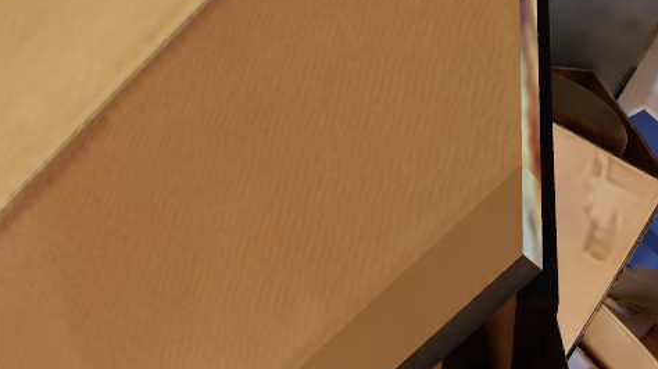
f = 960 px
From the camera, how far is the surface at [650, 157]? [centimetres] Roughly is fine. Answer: It's roughly 73 cm from the lens.
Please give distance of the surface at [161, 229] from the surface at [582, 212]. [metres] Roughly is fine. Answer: Looks like 0.65 m.
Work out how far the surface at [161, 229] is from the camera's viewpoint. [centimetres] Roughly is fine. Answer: 11 cm.
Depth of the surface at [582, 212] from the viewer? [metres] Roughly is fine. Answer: 0.72 m.
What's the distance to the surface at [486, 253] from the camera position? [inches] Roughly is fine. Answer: 3 in, roughly.
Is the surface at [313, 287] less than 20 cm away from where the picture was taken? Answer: Yes.
